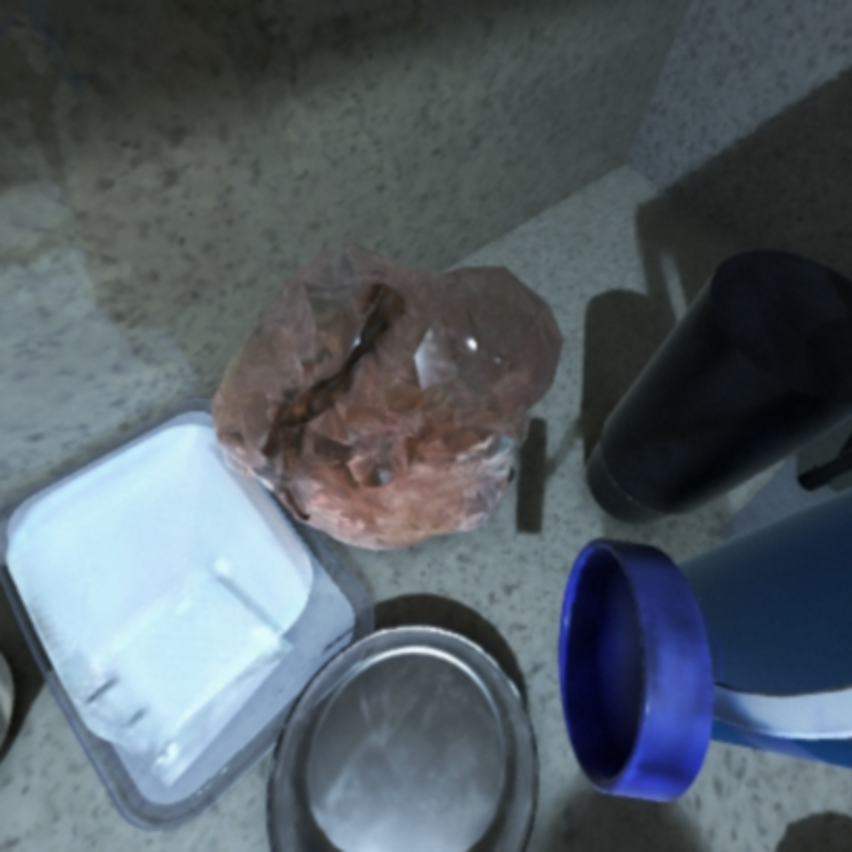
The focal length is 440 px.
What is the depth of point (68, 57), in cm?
16.4
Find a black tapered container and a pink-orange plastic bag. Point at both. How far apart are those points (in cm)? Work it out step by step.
Black tapered container: at (712, 410), depth ≈ 19.6 cm
Pink-orange plastic bag: at (380, 418), depth ≈ 20.6 cm
Gap in the image plane ≈ 15.1 cm
Depth gap = 20.6 - 19.6 = 1.0 cm
Total distance = √(gap in the image plane² + depth gap²) = √(15.1² + 1.0²) = 15.1 cm
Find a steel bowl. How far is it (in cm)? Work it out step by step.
Pixel: (416, 817)
Opposite edges: (269, 781), (538, 781)
Apparent size = 538 - 269 = 269 px
True size ≈ 13.3 cm
Depth = focal length · true size / apparent size = 440 · 13.3 / 269 = 21.8 cm
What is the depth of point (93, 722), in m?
0.226
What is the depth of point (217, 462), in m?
0.294
